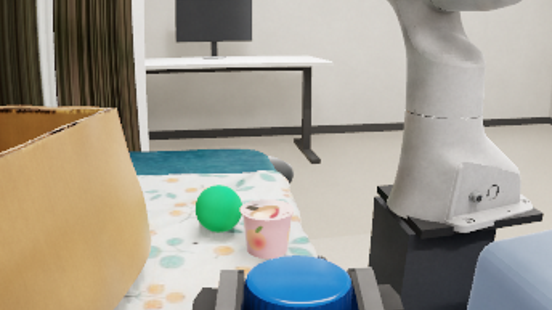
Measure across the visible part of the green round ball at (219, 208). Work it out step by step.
Physical span ≈ 5.9 cm
Endpoints: (219, 184), (219, 232)
Span in pixels = 232 - 184 = 48 px
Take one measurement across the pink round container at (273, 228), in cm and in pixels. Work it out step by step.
Physical span ≈ 5.1 cm
Endpoints: (244, 228), (290, 228)
Span in pixels = 290 - 244 = 46 px
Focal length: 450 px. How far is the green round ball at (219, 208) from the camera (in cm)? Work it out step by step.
Distance from the camera = focal length · physical span / span in pixels = 450 · 5.9 / 48 = 55.3 cm
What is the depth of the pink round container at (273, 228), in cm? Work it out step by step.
Distance from the camera = focal length · physical span / span in pixels = 450 · 5.1 / 46 = 49.9 cm
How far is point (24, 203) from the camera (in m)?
0.278
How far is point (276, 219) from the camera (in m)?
0.480
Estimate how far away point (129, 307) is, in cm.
39.2
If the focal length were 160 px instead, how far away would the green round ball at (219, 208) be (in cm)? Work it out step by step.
Distance from the camera = focal length · physical span / span in pixels = 160 · 5.9 / 48 = 19.7 cm
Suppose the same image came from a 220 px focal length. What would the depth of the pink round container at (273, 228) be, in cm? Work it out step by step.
Distance from the camera = focal length · physical span / span in pixels = 220 · 5.1 / 46 = 24.4 cm
